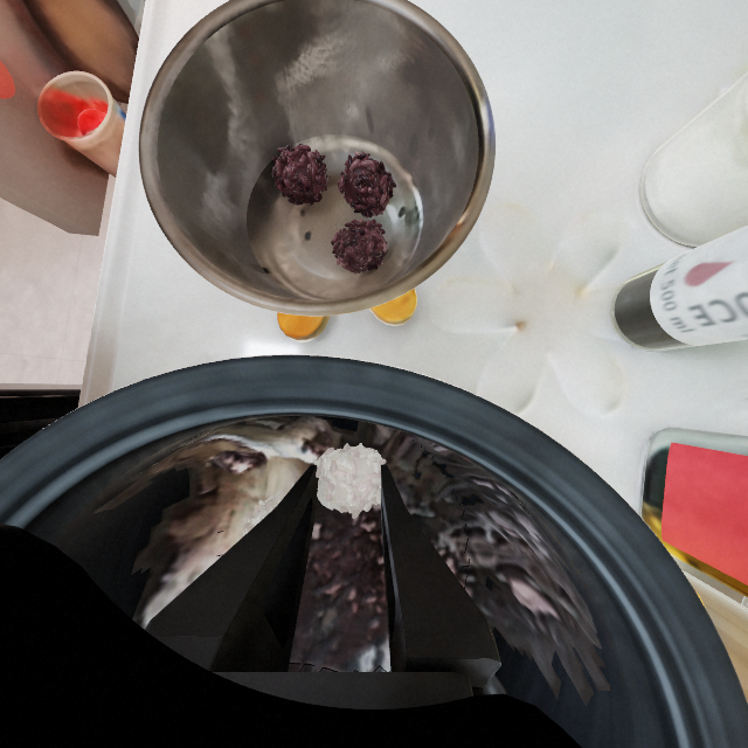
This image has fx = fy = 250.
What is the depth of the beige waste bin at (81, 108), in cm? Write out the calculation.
Physical size ≈ 21.9 cm
Opposite edges: (70, 146), (108, 90)
Size in the image = √((108 − 70)² + (146 − 90)²) = 68 px
Distance from the camera = focal length × physical size ÷ size in the image = 250 × 21.9 ÷ 68 = 80.5 cm
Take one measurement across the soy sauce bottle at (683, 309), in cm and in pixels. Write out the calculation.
Physical size ≈ 6.1 cm
Opposite edges: (677, 256), (688, 346)
Size in the image = √((688 − 677)² + (346 − 256)²) = 91 px
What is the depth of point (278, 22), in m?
0.137
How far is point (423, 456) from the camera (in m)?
0.186
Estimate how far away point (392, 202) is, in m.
0.194
